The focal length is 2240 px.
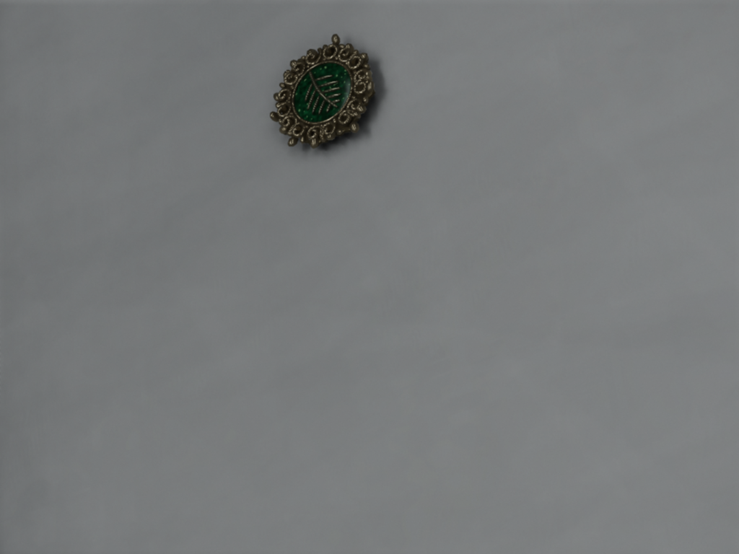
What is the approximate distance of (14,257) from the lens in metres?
0.750

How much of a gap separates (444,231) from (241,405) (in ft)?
0.266

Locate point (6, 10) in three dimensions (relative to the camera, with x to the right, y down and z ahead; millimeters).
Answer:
(-130, -96, 805)

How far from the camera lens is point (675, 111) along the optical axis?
25.09 inches

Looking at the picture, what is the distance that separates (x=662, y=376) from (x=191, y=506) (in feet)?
0.500

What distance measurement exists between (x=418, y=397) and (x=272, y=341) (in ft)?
0.192

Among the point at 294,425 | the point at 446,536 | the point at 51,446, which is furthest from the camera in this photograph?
the point at 51,446

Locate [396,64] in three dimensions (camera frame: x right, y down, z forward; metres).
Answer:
(0.008, -0.066, 0.699)

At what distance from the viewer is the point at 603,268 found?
0.628m

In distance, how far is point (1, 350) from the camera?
735mm

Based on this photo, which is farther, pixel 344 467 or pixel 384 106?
pixel 384 106

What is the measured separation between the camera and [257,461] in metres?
0.662

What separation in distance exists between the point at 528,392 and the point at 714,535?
73 mm

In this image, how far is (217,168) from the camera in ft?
2.360

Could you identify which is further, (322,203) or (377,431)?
(322,203)

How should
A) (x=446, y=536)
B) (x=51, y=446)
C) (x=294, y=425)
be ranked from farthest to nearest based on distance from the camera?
(x=51, y=446), (x=294, y=425), (x=446, y=536)

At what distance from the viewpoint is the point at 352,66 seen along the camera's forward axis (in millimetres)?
701

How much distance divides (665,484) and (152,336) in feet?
0.619

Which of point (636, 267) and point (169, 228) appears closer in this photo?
point (636, 267)

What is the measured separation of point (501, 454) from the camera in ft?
2.033

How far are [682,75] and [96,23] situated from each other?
0.231 meters

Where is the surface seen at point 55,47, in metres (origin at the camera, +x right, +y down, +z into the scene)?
(-0.110, -0.080, 0.783)

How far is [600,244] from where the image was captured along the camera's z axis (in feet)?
2.072
